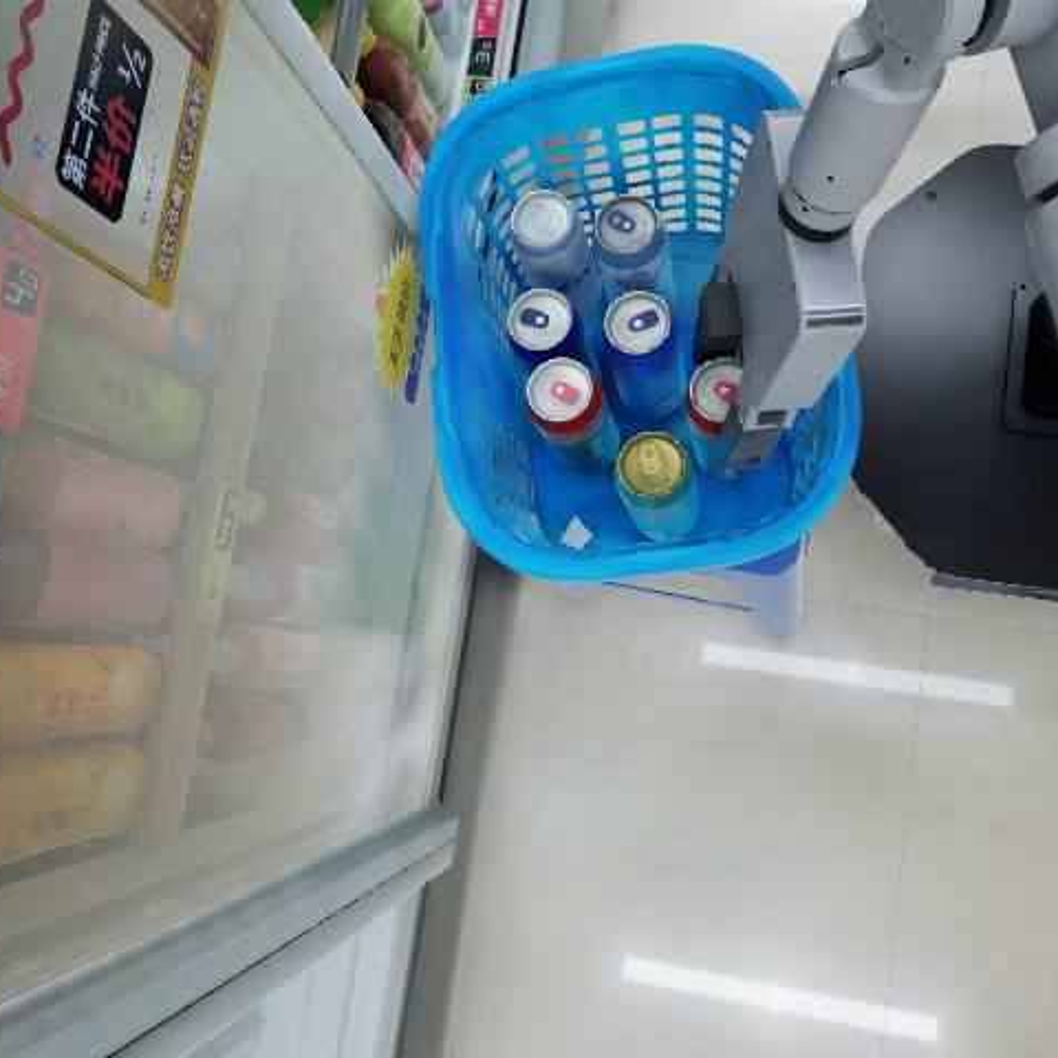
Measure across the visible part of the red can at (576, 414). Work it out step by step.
Actual size ≈ 6.2 cm
Edges: (540, 433), (605, 400)
Size in the image = √((605 − 540)² + (433 − 400)²) = 73 px
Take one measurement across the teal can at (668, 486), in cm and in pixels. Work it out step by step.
Actual size ≈ 6.5 cm
Edges: (617, 486), (696, 486)
Size in the image = 696 − 617 = 79 px
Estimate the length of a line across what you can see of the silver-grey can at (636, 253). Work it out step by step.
Actual size ≈ 6.6 cm
Edges: (595, 259), (670, 249)
Size in the image = √((670 − 595)² + (259 − 249)²) = 76 px
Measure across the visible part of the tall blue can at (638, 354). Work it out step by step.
Actual size ≈ 6.2 cm
Edges: (608, 359), (680, 349)
Size in the image = √((680 − 608)² + (359 − 349)²) = 73 px
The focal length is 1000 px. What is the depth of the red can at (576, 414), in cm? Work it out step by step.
Depth = focal length × actual size / size in the image = 1000 × 6.2 / 73 = 84.9 cm
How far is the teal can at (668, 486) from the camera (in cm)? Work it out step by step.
Depth = focal length × actual size / size in the image = 1000 × 6.5 / 79 = 82.3 cm
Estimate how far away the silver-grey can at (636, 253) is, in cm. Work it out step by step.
Depth = focal length × actual size / size in the image = 1000 × 6.6 / 76 = 86.8 cm
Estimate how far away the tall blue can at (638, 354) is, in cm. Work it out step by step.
Depth = focal length × actual size / size in the image = 1000 × 6.2 / 73 = 84.9 cm
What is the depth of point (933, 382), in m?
1.162
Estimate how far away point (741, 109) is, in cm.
80.7
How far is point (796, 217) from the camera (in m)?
0.567
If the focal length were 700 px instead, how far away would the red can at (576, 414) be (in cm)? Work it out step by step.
Depth = focal length × actual size / size in the image = 700 × 6.2 / 73 = 59.5 cm
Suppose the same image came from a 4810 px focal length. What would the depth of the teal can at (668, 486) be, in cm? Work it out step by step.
Depth = focal length × actual size / size in the image = 4810 × 6.5 / 79 = 395.8 cm
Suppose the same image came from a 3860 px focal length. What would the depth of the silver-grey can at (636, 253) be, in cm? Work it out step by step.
Depth = focal length × actual size / size in the image = 3860 × 6.6 / 76 = 335.2 cm
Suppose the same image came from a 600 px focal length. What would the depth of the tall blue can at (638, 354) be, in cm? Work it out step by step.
Depth = focal length × actual size / size in the image = 600 × 6.2 / 73 = 51.0 cm
